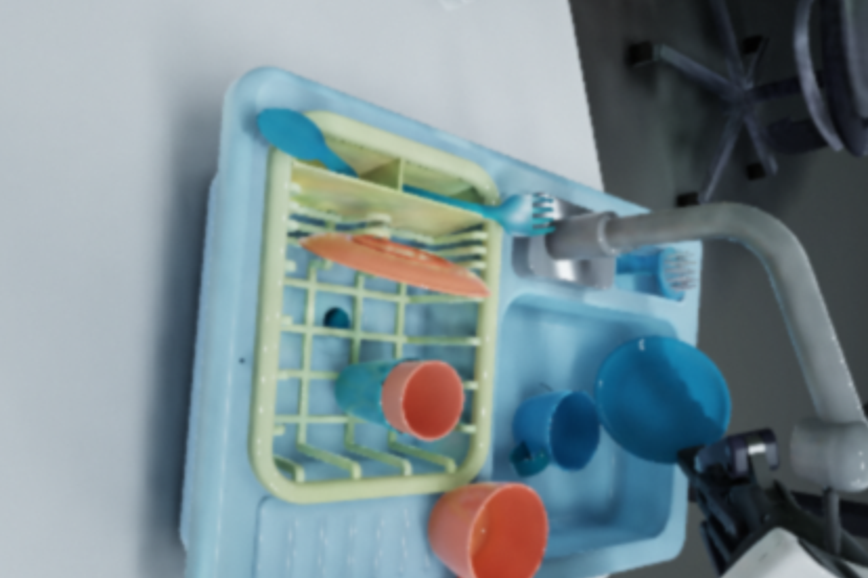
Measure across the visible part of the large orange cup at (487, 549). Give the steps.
True size ≈ 5.9 cm
Opposite edges: (444, 564), (546, 529)
Size in pixels = √((546 − 444)² + (564 − 529)²) = 108 px
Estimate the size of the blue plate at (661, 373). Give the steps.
True size ≈ 8.9 cm
Opposite edges: (626, 341), (689, 446)
Size in pixels = √((689 − 626)² + (446 − 341)²) = 122 px
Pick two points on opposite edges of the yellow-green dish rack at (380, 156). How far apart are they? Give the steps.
True size ≈ 18.1 cm
Opposite edges: (364, 498), (389, 132)
Size in pixels = √((389 − 364)² + (498 − 132)²) = 367 px
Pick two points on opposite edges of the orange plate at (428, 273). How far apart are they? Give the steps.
True size ≈ 9.1 cm
Opposite edges: (307, 236), (488, 288)
Size in pixels = √((488 − 307)² + (288 − 236)²) = 188 px
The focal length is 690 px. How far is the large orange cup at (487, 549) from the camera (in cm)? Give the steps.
Depth = focal length × true size / size in pixels = 690 × 5.9 / 108 = 37.7 cm
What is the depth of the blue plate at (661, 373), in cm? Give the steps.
Depth = focal length × true size / size in pixels = 690 × 8.9 / 122 = 50.3 cm
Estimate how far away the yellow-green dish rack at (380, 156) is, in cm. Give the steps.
Depth = focal length × true size / size in pixels = 690 × 18.1 / 367 = 34.0 cm
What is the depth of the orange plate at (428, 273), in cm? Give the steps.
Depth = focal length × true size / size in pixels = 690 × 9.1 / 188 = 33.4 cm
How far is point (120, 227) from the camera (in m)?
0.359
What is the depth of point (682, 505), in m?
0.554
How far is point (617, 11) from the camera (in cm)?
169.0
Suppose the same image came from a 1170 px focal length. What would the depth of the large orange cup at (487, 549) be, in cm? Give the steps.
Depth = focal length × true size / size in pixels = 1170 × 5.9 / 108 = 63.9 cm
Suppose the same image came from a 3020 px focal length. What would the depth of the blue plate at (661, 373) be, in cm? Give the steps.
Depth = focal length × true size / size in pixels = 3020 × 8.9 / 122 = 220.3 cm
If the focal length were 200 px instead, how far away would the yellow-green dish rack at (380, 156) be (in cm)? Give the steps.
Depth = focal length × true size / size in pixels = 200 × 18.1 / 367 = 9.9 cm
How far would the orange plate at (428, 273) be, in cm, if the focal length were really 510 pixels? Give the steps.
Depth = focal length × true size / size in pixels = 510 × 9.1 / 188 = 24.7 cm
